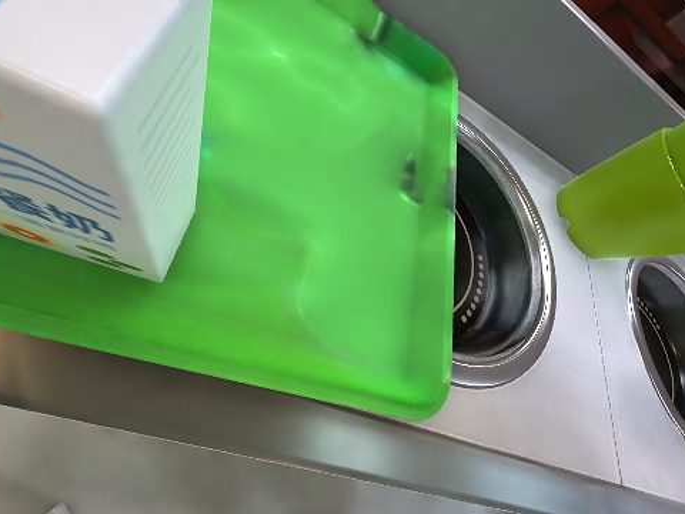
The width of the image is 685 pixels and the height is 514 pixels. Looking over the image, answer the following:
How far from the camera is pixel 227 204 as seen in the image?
0.138 meters

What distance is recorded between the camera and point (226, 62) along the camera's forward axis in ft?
0.535

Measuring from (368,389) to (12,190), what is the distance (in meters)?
0.142

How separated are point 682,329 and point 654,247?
274mm

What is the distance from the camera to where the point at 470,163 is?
29.7cm

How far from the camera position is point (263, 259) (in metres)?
0.140

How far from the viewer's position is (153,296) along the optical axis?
0.110 metres

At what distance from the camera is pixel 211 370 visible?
0.102 m

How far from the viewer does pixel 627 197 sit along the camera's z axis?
26.8 cm

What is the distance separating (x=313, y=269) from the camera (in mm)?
153

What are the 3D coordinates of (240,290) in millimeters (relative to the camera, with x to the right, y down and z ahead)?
(-51, 17, 130)

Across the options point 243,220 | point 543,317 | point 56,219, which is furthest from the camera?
point 543,317

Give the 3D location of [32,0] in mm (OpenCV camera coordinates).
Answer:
(-37, -31, 28)

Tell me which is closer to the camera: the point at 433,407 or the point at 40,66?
the point at 40,66

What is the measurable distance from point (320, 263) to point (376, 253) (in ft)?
0.131

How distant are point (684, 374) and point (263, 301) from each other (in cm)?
58.1

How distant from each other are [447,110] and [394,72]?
5.6 centimetres

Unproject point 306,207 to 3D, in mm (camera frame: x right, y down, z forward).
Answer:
(-23, -28, 162)

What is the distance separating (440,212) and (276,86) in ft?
0.451

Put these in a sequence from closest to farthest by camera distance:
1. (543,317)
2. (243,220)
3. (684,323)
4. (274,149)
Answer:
(243,220) → (274,149) → (543,317) → (684,323)

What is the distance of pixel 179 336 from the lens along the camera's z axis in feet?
0.336

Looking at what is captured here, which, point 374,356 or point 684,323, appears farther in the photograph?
point 684,323

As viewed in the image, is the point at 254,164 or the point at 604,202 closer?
the point at 254,164
